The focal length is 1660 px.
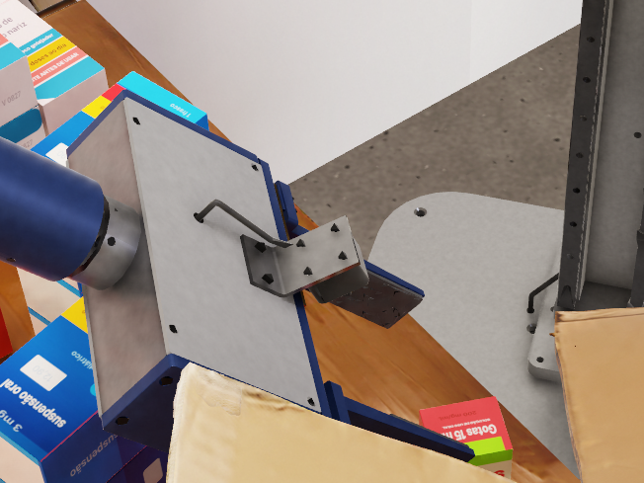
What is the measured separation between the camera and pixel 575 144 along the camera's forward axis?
1304mm

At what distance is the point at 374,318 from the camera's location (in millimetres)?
799

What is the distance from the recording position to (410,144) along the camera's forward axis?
2.173 m

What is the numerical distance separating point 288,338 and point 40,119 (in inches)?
17.23

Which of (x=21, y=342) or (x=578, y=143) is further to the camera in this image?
(x=578, y=143)

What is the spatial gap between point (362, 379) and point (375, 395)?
0.014 metres

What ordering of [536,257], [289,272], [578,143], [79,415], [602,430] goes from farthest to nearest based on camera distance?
[536,257]
[578,143]
[79,415]
[289,272]
[602,430]

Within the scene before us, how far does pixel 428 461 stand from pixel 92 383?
0.273 m

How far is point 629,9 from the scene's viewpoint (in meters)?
1.237

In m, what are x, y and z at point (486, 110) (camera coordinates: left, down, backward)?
(-0.219, -0.175, -2.210)

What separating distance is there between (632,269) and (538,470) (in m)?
0.572

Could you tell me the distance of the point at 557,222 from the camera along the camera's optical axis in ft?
5.226

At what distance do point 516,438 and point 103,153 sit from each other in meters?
0.327

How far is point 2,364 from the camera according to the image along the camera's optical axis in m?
0.767

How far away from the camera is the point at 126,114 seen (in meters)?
0.696

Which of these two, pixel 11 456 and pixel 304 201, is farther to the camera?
pixel 304 201

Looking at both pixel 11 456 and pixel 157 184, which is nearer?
pixel 157 184

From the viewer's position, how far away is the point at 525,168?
213.4cm

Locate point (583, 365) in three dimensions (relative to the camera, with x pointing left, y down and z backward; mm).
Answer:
(-103, 49, -651)

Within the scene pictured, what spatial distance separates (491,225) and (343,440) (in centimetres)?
109.6

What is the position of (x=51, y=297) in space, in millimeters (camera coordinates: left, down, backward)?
(146, 30, -894)

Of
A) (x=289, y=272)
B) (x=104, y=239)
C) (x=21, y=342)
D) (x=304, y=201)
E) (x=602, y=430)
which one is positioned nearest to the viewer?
(x=602, y=430)

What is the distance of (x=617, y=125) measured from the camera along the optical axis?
52.17 inches
